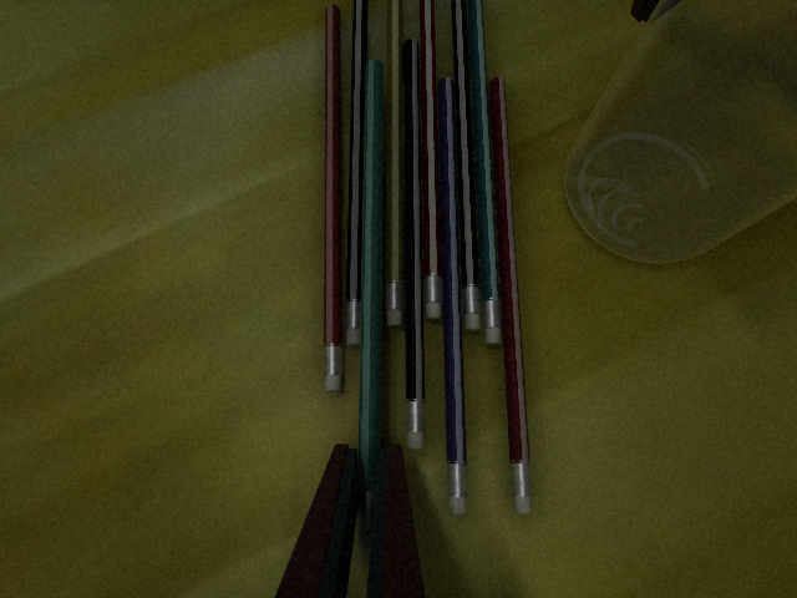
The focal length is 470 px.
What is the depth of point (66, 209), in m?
0.205
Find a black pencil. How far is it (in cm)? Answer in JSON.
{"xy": [415, 300], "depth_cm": 18.4}
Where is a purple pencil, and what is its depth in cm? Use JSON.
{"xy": [455, 373], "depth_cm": 17.7}
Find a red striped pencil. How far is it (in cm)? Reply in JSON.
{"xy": [430, 115], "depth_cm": 20.7}
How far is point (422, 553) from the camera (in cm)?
16.7
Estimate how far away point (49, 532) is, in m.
0.170
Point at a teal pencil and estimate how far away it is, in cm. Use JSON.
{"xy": [366, 422], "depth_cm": 15.3}
